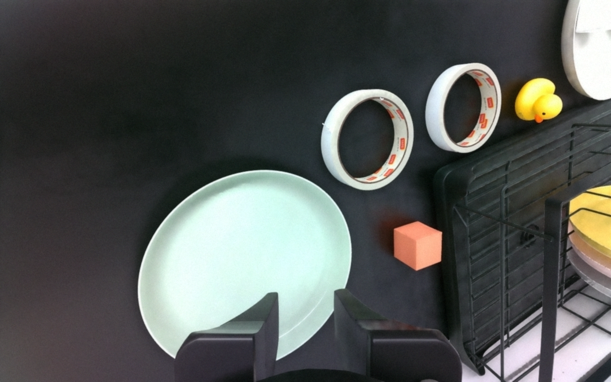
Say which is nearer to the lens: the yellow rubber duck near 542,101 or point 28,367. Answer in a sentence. Of the yellow rubber duck near 542,101 and point 28,367, the shallower in depth is point 28,367.
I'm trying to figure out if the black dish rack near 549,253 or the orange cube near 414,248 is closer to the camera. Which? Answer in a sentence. Depth-wise, of the black dish rack near 549,253 and the orange cube near 414,248, the nearer is the black dish rack.
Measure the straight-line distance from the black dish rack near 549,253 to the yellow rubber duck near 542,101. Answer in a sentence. The straight-line distance between the black dish rack near 549,253 and the yellow rubber duck near 542,101 is 18.7 cm.
